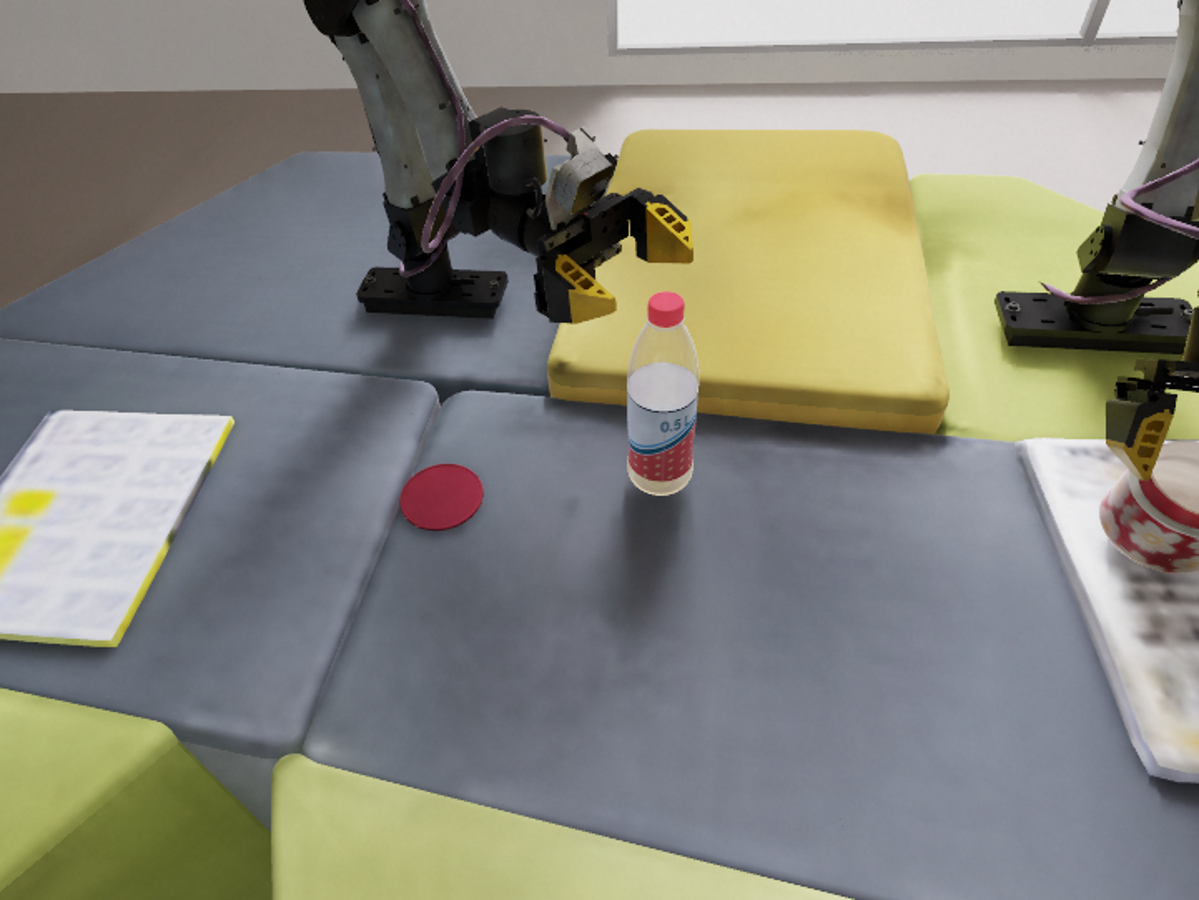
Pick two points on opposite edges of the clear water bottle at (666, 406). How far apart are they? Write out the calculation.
True span ~ 6.5 cm
Opposite edges: (626, 406), (696, 406)
Apparent span = 696 - 626 = 70 px
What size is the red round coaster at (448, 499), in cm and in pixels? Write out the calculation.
True span ~ 9.0 cm
Opposite edges: (400, 497), (483, 497)
Apparent span = 483 - 400 = 83 px
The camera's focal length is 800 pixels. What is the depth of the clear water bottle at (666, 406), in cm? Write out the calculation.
Distance from the camera = focal length * true span / apparent span = 800 * 6.5 / 70 = 74.3 cm
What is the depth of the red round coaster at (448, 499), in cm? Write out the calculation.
Distance from the camera = focal length * true span / apparent span = 800 * 9.0 / 83 = 86.7 cm
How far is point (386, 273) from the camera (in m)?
1.108
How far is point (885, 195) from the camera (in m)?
1.096
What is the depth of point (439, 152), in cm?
80.7
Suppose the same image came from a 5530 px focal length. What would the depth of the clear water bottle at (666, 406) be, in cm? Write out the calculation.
Distance from the camera = focal length * true span / apparent span = 5530 * 6.5 / 70 = 513.5 cm
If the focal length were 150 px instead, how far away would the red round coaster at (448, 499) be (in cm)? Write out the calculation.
Distance from the camera = focal length * true span / apparent span = 150 * 9.0 / 83 = 16.3 cm
